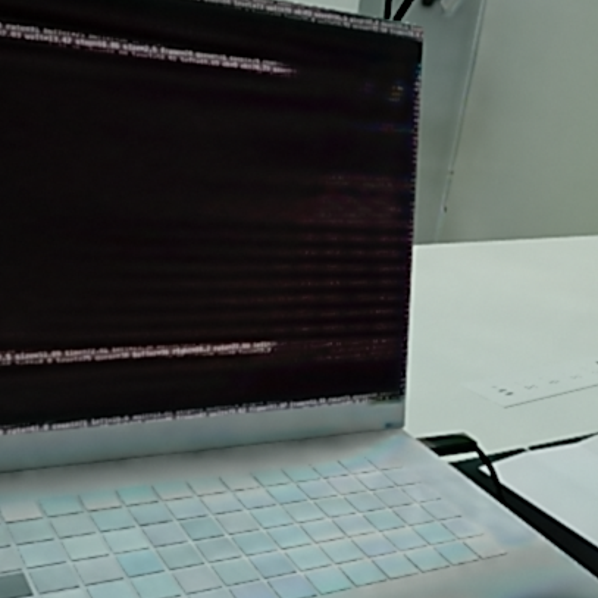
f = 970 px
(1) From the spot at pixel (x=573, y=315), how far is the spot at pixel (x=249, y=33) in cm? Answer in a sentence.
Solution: My estimate is 101 cm.
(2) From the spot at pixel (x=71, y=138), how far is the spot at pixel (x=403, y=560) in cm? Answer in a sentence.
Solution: My estimate is 26 cm.
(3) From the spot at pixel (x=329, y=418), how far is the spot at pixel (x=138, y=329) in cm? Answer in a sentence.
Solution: My estimate is 13 cm.
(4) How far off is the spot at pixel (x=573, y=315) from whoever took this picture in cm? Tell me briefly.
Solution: About 142 cm from the camera.
